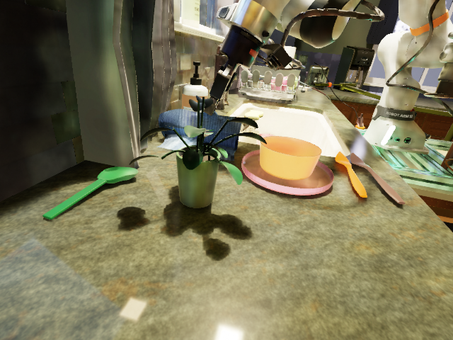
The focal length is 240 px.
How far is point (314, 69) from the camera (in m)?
2.025
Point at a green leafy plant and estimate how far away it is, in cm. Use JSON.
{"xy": [190, 169], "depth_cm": 31.0}
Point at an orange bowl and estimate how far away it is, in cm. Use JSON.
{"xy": [299, 161], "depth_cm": 42.9}
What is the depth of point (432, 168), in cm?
78.5
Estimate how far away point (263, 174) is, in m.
0.477
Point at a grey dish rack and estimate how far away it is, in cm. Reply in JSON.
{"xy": [265, 93], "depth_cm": 138.0}
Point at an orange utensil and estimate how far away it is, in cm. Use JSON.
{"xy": [342, 159], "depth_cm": 57.9}
